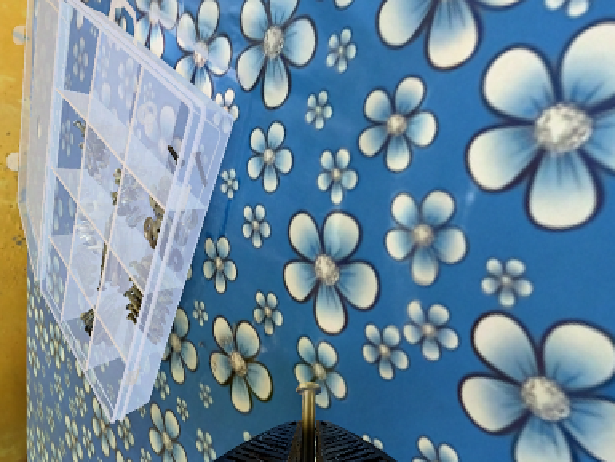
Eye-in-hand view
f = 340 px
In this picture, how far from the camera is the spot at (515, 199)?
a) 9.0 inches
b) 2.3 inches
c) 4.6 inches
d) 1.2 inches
c) 4.6 inches
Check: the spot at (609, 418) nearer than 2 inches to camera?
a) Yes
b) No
b) No
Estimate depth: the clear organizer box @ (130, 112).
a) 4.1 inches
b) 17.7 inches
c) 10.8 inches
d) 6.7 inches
c) 10.8 inches
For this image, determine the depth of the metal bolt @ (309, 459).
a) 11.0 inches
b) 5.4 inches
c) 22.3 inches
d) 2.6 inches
b) 5.4 inches
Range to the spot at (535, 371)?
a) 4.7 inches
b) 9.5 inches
a) 4.7 inches
